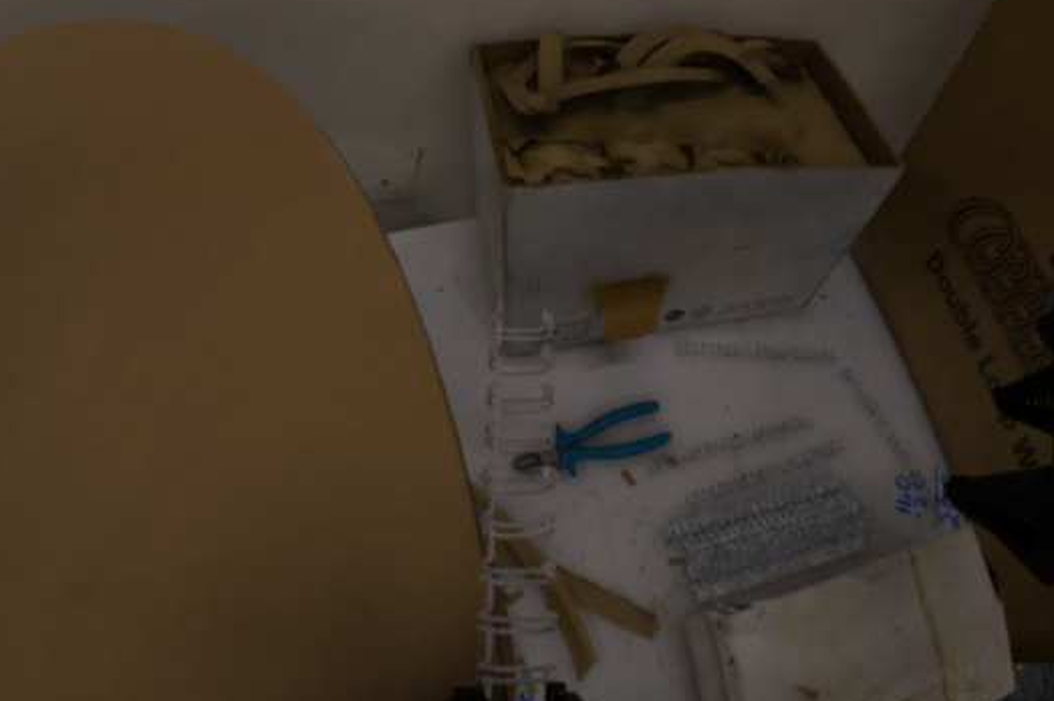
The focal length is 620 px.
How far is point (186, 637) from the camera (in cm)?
9.7
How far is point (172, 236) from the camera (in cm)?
12.8
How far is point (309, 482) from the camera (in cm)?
10.8
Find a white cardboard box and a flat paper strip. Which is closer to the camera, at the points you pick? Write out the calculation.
White cardboard box: pixel (700, 210), depth ≈ 42.0 cm
Flat paper strip: pixel (585, 593), depth ≈ 51.2 cm
Comparison: 42.0 < 51.2
Answer: white cardboard box
